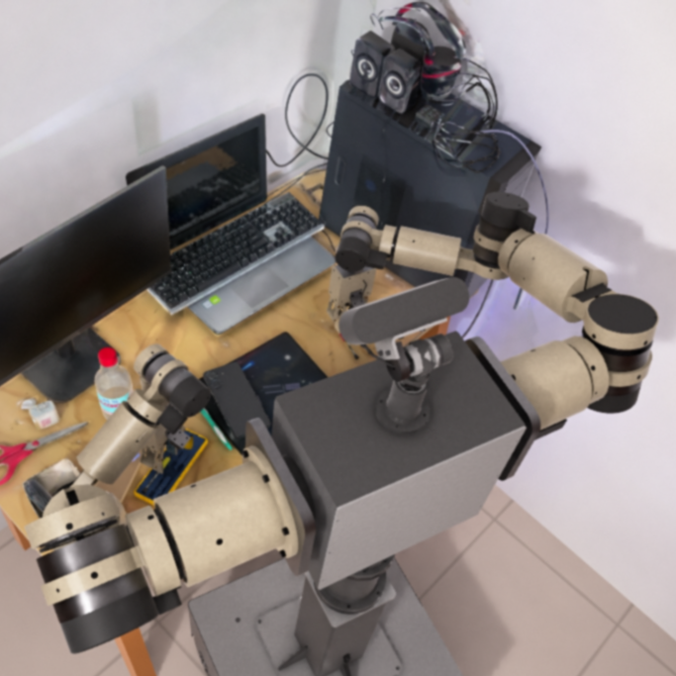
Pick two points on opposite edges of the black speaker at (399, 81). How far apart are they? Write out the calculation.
True size ≈ 11.2 cm
Edge pixels: (395, 109), (404, 51)
Size in pixels = sqrt((404 - 395)^2 + (109 - 51)^2) = 59 px
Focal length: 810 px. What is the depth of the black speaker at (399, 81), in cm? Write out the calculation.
Depth = focal length * true size / size in pixels = 810 * 11.2 / 59 = 153.8 cm
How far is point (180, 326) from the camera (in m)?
1.77
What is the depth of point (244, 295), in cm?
182.2
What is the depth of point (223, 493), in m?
1.01
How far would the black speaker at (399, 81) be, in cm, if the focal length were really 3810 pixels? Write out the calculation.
Depth = focal length * true size / size in pixels = 3810 * 11.2 / 59 = 723.3 cm
